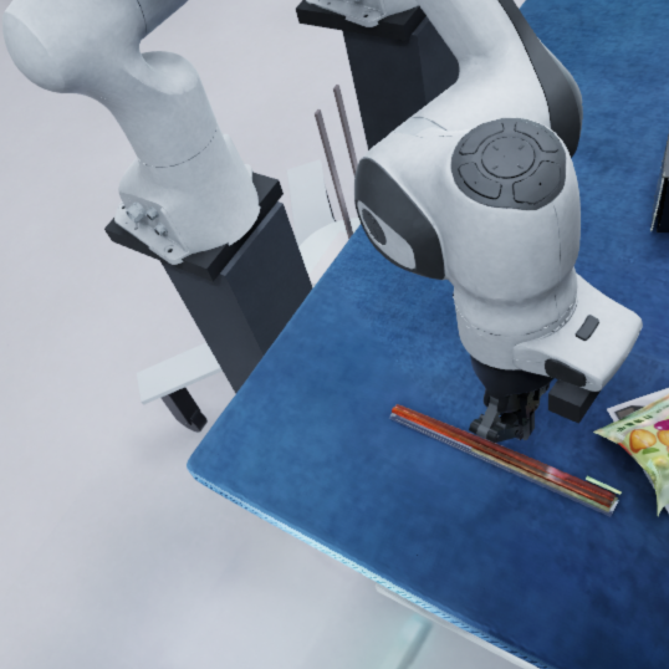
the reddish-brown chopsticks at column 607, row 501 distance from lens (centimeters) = 80.3
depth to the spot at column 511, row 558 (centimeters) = 79.4
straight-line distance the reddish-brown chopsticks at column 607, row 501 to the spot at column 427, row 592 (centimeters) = 19.3
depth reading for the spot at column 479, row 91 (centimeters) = 62.3
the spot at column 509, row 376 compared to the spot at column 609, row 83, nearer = spot at column 509, row 376
